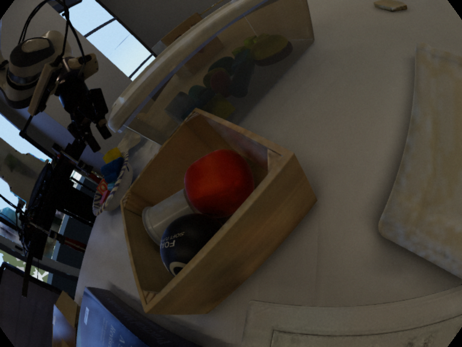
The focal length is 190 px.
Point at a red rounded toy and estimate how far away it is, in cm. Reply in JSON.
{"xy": [222, 183], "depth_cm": 13.5}
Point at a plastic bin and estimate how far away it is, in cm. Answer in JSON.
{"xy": [212, 80], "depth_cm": 18.2}
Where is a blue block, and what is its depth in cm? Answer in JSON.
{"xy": [107, 172], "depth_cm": 30.6}
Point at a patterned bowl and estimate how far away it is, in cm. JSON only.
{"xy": [122, 183], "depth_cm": 31.3}
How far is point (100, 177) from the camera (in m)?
0.433
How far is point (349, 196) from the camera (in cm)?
12.0
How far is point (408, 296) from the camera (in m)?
0.061
